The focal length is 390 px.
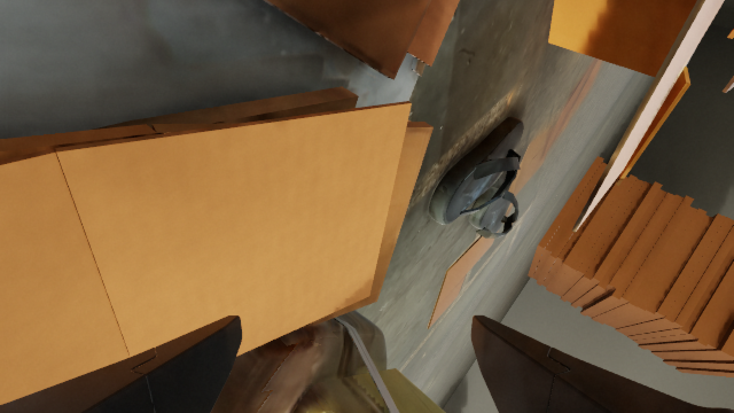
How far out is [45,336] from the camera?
0.156m

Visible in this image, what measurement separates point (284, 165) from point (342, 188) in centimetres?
4.1

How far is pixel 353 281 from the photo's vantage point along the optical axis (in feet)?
0.906

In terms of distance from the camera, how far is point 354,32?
8.84 inches

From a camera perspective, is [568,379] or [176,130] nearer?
[568,379]

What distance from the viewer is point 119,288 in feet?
0.559

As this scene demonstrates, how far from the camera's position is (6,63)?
5.25 inches

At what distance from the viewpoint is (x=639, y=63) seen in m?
0.571

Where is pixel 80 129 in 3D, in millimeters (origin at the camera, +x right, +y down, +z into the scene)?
(-117, -32, 161)

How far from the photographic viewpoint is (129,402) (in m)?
0.087

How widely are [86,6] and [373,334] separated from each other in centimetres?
35.1

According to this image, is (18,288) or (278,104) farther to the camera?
(278,104)

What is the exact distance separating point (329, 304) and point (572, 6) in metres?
0.555

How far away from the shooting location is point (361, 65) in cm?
27.7

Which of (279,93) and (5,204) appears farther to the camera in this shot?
(279,93)

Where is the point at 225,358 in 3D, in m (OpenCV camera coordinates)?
(-0.047, 0.051, 0.131)

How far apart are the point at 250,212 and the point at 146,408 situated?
0.106 meters
